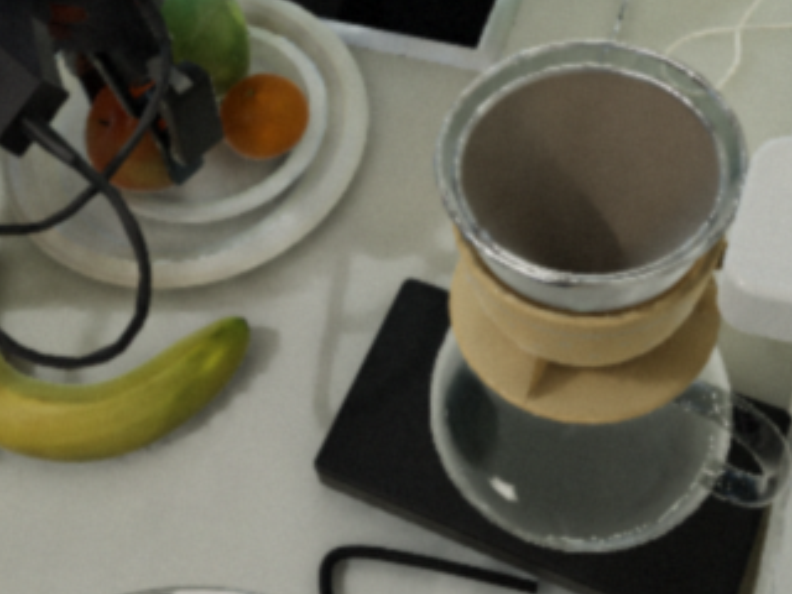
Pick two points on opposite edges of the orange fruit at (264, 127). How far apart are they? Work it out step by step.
Real size ≈ 5.0 cm
Endpoints: (264, 72), (264, 157)
Apparent size = 157 - 72 = 85 px
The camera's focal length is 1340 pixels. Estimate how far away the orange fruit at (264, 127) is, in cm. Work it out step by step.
Distance from the camera = focal length · real size / apparent size = 1340 · 5.0 / 85 = 78.8 cm
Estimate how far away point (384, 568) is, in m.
0.650
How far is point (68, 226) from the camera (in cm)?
78.3
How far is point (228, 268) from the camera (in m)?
0.744
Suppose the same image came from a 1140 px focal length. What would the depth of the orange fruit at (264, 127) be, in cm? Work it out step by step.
Distance from the camera = focal length · real size / apparent size = 1140 · 5.0 / 85 = 67.1 cm
